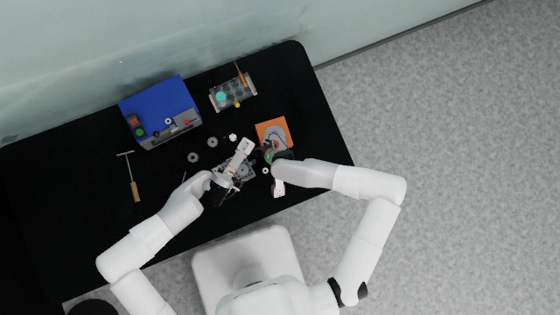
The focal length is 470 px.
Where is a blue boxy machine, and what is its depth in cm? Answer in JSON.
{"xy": [170, 100], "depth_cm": 160.7}
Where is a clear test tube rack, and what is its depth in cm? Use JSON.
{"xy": [238, 87], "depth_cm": 172.8}
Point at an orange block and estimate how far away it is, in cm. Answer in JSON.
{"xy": [266, 124], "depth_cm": 173.7}
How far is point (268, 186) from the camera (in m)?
1.769
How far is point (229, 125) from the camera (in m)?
1.783
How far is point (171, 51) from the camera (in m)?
1.493
